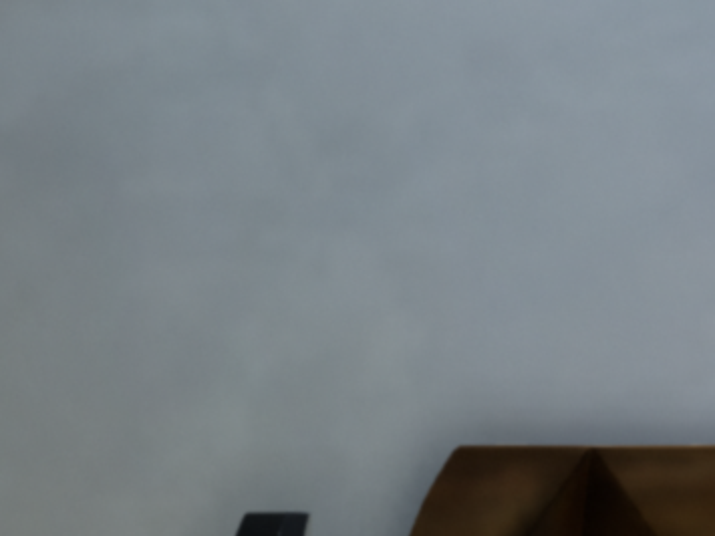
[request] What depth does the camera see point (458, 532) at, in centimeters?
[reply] 16.2 centimeters.
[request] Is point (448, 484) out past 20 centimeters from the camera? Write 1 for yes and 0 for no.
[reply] 0
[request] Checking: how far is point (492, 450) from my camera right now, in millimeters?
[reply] 164 millimeters.
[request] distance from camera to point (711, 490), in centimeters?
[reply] 16.2 centimeters.
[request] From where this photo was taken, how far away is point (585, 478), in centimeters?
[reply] 16.6 centimeters.
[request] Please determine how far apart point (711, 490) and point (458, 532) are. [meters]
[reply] 0.028 meters.
